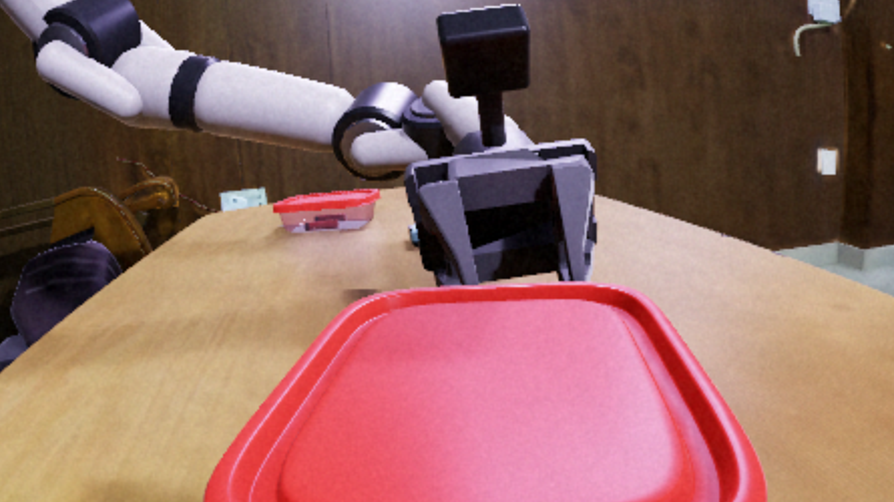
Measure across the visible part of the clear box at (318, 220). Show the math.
True size ~ 11.2 cm
Edges: (283, 225), (373, 213)
Apparent size = sqrt((373 - 283)**2 + (225 - 213)**2) = 91 px
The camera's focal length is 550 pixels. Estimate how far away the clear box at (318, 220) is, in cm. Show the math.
Depth = focal length * true size / apparent size = 550 * 11.2 / 91 = 67.7 cm
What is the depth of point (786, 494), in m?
0.152
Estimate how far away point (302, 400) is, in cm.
14.9
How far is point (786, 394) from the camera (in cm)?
21.1
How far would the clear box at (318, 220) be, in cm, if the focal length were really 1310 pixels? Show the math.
Depth = focal length * true size / apparent size = 1310 * 11.2 / 91 = 161.2 cm
